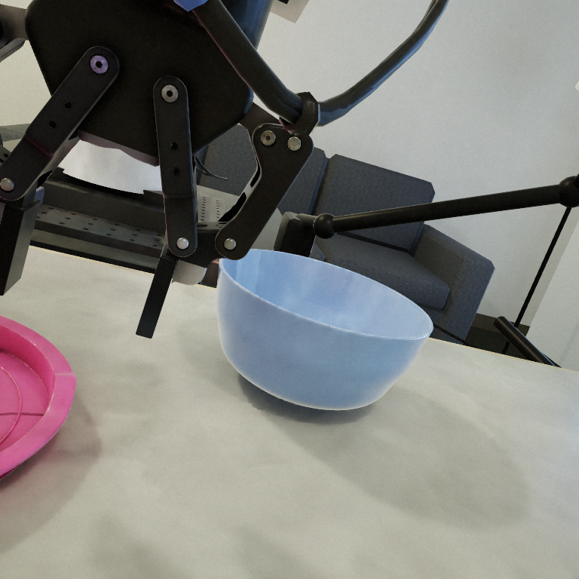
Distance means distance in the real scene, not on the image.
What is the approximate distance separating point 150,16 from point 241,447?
209 mm

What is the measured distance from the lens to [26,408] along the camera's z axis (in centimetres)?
25.8

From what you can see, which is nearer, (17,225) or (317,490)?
(17,225)

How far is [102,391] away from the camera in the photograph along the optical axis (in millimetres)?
298

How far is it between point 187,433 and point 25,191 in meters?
0.150

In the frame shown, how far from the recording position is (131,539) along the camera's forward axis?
20.8 centimetres

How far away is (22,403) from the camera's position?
26.1 cm

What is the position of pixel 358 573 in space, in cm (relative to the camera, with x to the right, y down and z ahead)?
(3.0, 12.2, 22.6)

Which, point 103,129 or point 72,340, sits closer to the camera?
point 103,129

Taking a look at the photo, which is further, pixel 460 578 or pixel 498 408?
pixel 498 408

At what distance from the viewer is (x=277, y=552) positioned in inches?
8.80

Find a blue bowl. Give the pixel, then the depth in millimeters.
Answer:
(320, 333), 288 millimeters

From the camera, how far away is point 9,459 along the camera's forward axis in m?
0.205

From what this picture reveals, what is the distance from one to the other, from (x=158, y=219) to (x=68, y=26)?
46.6 centimetres

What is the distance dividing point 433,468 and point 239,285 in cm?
16.4

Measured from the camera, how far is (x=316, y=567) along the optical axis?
8.74 inches

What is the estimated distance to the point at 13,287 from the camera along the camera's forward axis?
1.280ft

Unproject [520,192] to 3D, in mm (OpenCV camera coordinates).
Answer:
(269, -113, 611)
